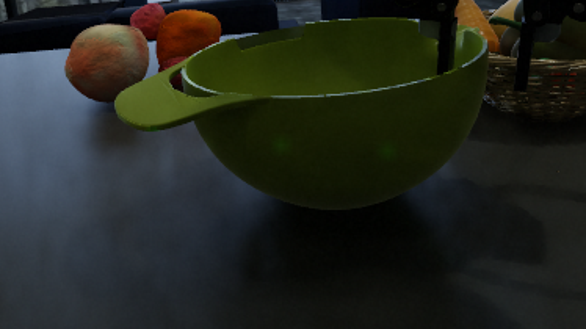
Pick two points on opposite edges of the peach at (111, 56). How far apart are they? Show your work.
True size ≈ 8.7 cm
Edge pixels: (72, 85), (142, 34)
Size in pixels = √((142 − 72)² + (85 − 34)²) = 87 px
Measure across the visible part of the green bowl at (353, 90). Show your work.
True size ≈ 19.0 cm
Edge pixels: (116, 114), (477, 114)
Size in pixels = 477 − 116 = 361 px
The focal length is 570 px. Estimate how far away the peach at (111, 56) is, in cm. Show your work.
Depth = focal length × true size / size in pixels = 570 × 8.7 / 87 = 57.0 cm
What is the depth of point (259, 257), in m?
0.311
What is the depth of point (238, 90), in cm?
41.9
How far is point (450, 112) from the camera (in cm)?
29.1
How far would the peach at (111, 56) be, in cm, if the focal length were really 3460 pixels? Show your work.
Depth = focal length × true size / size in pixels = 3460 × 8.7 / 87 = 346.0 cm
